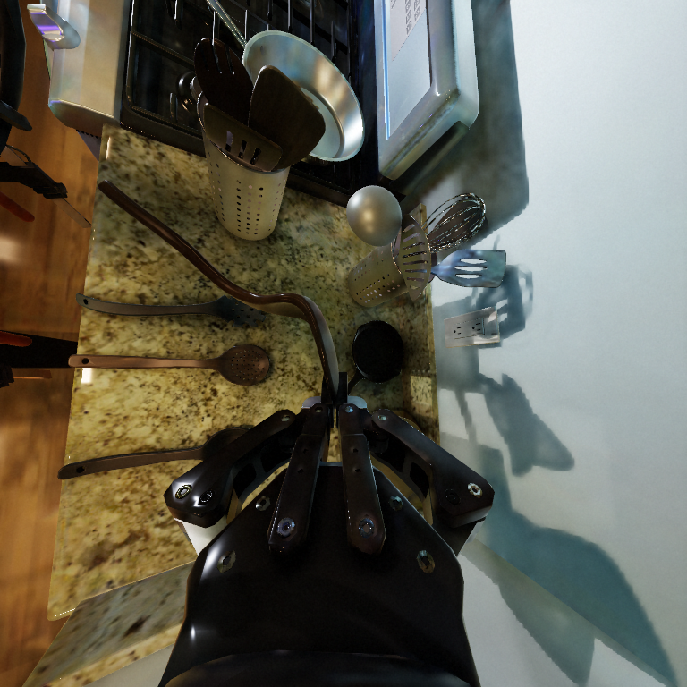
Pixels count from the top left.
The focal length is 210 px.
The 3D distance between the dark grey pasta server at column 221, row 306 and the metal slotted spatula at column 493, row 263 comes to 49.7 centimeters.
Seen from the camera, pixel column 342, row 149 lies at a depth of 53.2 centimeters.
When the slotted metal utensil at column 415, row 294 and the dark grey pasta server at column 221, row 306 are compared by camera distance, the farther is the dark grey pasta server.
Measured from the camera, the dark slotted spatula at column 215, row 124 is 20.3 centimeters away.
The segment joining pixel column 342, row 149 and pixel column 434, row 62 has a length of 24.0 centimeters.
The actual distance between the stove grate at column 296, row 14 and pixel column 403, row 503 is close to 101.1 centimeters.
The Euclidean distance from pixel column 101, row 605 to the dark slotted spatula at column 215, row 124 measures 61.7 centimeters.
